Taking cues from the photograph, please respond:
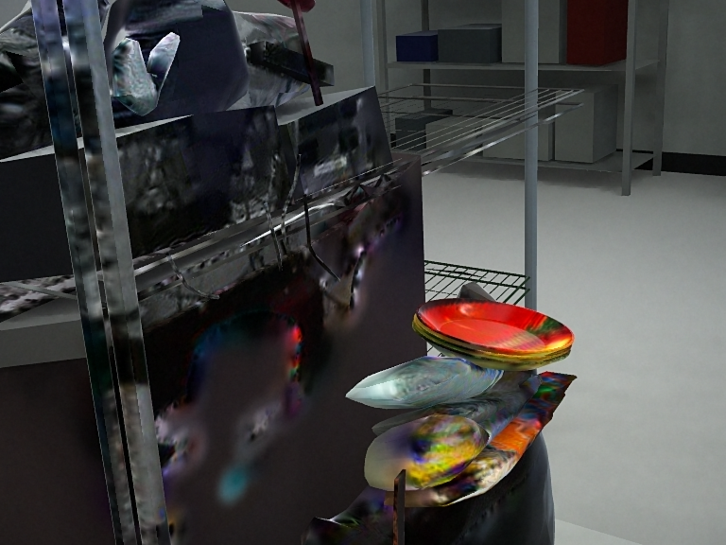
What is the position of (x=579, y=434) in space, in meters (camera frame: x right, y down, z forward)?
(0.471, 0.354, 2.079)

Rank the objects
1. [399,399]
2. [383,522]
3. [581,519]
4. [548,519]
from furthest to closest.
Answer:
1. [581,519]
2. [548,519]
3. [383,522]
4. [399,399]

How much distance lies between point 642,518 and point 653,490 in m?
0.106

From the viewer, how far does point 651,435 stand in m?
2.058

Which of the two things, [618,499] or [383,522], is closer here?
[383,522]

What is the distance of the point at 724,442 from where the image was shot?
2.015 meters

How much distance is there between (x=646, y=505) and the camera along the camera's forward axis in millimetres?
1804

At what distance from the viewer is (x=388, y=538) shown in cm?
85.4

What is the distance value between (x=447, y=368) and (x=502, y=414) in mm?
82

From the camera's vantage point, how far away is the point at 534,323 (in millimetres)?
896

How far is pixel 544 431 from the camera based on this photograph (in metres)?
2.099

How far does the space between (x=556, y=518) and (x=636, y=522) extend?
0.145 m

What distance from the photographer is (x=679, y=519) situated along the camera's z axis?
1.754 meters

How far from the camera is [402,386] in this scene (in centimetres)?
77.7

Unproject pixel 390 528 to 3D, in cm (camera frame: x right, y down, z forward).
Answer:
(2.5, 23.3, 87.0)

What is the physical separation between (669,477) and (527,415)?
115.9 cm

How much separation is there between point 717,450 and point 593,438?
0.253 m

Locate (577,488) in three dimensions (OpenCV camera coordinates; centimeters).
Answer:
(42.1, 42.5, 187.3)

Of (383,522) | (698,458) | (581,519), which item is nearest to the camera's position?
(383,522)

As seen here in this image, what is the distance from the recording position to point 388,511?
0.880m

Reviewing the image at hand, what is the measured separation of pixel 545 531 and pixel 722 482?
2.991 ft

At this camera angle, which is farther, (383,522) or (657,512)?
(657,512)
